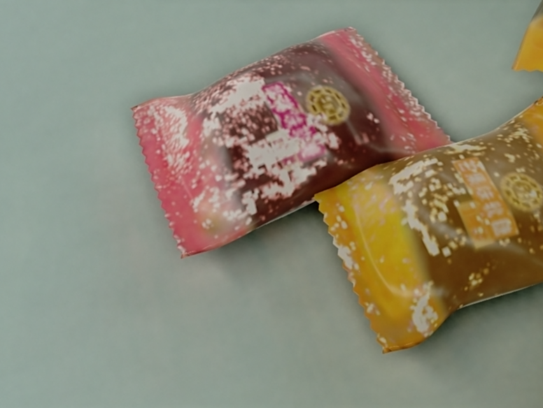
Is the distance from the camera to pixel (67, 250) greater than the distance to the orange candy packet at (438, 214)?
Yes

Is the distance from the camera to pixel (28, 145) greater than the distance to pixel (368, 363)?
Yes

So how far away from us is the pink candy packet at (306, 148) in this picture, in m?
About 0.325 m

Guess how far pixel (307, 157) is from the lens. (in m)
About 0.325 m

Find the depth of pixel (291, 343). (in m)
About 0.324 m

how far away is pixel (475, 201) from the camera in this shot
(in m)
About 0.304 m

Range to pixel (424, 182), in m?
About 0.309 m

